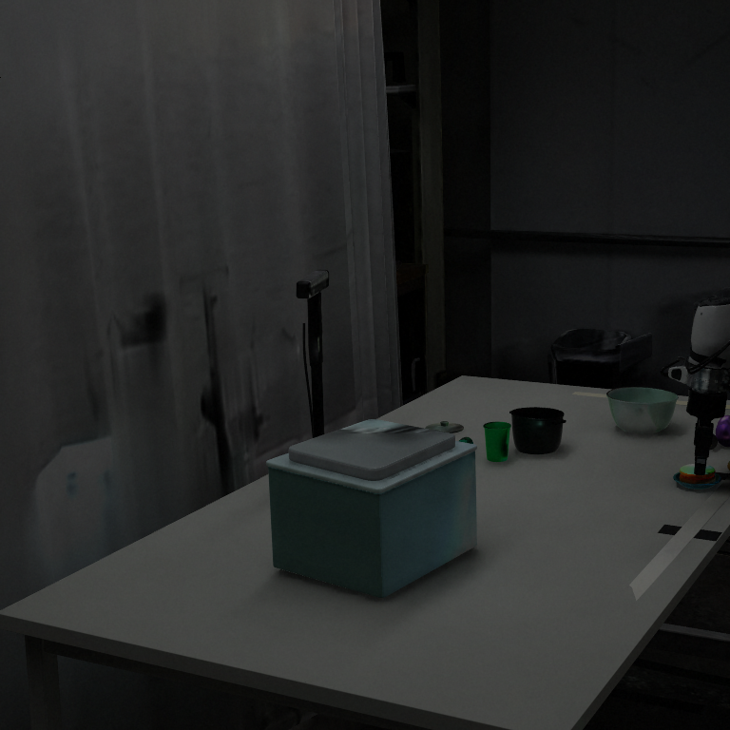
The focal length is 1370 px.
[request] I'd like the distance from the camera to point x=696, y=397. (Unit: m)
[reply] Somewhere near 2.70 meters.
[request] What's the range from the camera to the pale teal box at x=382, y=481? (Unit: m)
[reply] 2.21 meters or so.
[request] Camera-to-mint green bowl at x=646, y=408 range? (Unit: m)
[reply] I'd estimate 3.10 meters.
[request] farther from camera: the green cup at x=498, y=436 than point x=324, y=500?
[reply] yes
[request] how far the black pot at x=528, y=434 from the mint green bowl at x=646, y=408
(Unit: m)
[reply] Roughly 0.31 meters.
[request] Check: the black pot at x=528, y=434 nearer than 7 meters to camera?
[reply] yes
[request] Which of these is closer to the viewer: point x=360, y=1 or point x=575, y=622?
[reply] point x=575, y=622
[request] If you stretched a string from the green cup at x=498, y=436 straight to the pale teal box at x=382, y=481, how long would it be? (Unit: m)
[reply] Around 0.77 meters.
